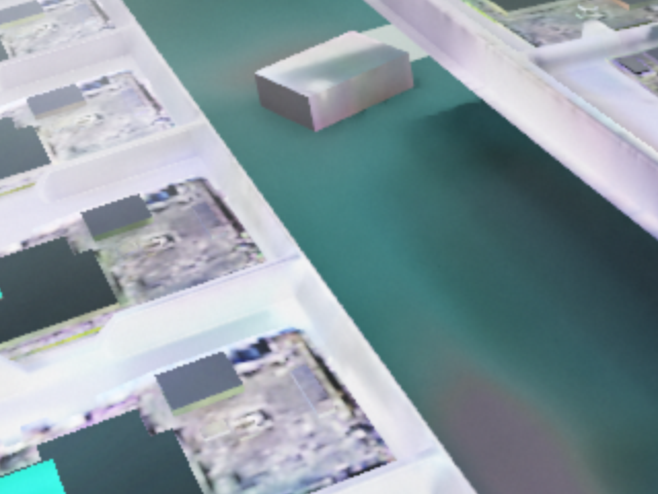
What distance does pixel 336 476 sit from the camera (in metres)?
0.29

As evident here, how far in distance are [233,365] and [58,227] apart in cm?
8.4

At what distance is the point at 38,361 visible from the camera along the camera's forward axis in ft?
1.13

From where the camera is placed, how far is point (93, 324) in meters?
0.35

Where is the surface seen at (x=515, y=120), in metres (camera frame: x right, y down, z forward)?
(0.050, -0.034, 0.427)

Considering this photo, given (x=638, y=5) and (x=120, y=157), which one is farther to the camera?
(x=638, y=5)

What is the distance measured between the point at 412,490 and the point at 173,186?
14.2 centimetres

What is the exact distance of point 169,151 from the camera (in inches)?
16.32

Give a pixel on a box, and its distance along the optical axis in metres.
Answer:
(317, 83), 0.582 metres

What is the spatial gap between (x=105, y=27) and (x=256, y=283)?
7.02 inches

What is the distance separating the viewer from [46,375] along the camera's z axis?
34.0 cm

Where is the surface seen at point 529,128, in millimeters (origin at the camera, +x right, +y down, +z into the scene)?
(53, -31, 421)

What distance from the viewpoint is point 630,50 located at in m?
0.44

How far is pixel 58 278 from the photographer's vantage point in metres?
0.37

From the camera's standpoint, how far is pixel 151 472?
0.30 metres

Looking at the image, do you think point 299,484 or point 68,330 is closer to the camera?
point 299,484

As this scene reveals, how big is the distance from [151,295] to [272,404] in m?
0.06

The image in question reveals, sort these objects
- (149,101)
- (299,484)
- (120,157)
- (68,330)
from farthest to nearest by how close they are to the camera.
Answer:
(149,101) > (120,157) > (68,330) > (299,484)
